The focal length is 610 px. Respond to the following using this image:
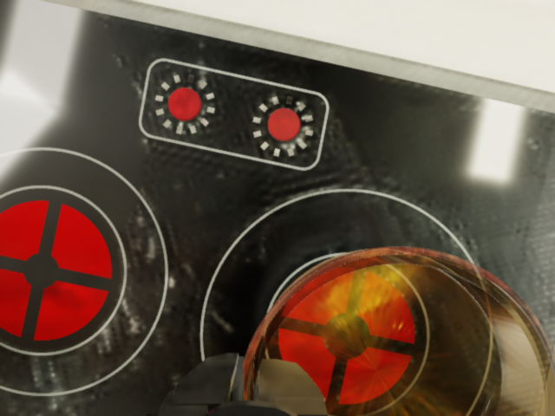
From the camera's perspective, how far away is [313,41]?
0.737 ft

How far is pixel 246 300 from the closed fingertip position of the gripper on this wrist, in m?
0.051

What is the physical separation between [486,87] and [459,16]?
0.029 metres

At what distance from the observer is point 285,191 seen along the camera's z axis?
22.5 centimetres

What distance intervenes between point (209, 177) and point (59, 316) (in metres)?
0.075

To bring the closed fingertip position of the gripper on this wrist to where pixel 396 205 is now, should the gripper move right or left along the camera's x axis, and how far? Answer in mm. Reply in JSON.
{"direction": "right", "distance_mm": 51}

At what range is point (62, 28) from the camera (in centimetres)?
22.3

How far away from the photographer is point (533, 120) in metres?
0.225

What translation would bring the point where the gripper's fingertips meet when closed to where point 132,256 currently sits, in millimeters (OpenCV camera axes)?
(-46, -36, 46)

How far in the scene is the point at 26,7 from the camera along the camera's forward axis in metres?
0.223

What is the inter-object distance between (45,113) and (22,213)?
0.037m

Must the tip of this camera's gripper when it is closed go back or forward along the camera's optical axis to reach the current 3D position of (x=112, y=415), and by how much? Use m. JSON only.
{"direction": "forward", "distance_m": 0.047}

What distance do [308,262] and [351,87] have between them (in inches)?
2.59

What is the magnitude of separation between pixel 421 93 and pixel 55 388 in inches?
6.79

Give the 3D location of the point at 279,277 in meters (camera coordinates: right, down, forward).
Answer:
(0.001, 0.026, 0.225)

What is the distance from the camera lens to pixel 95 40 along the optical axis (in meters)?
0.224

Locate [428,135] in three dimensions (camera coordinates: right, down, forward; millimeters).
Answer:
(55, -26, 225)

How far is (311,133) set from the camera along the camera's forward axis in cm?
22.4

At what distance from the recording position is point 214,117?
0.224 meters

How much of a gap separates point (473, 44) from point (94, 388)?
0.189 meters

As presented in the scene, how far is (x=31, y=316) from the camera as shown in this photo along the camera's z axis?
0.225 metres

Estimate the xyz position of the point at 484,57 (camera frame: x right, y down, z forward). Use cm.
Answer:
(7.7, -5.6, 22.9)
